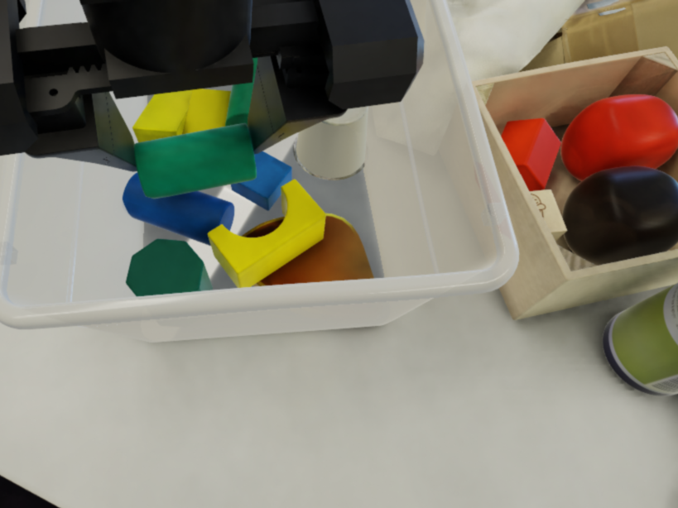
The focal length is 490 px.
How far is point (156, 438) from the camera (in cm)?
26.6
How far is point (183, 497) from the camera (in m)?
0.254
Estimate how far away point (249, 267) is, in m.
0.262
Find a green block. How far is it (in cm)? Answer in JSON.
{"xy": [223, 148], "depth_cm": 25.4}
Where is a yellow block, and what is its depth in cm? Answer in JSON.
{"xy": [236, 259], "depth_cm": 26.1}
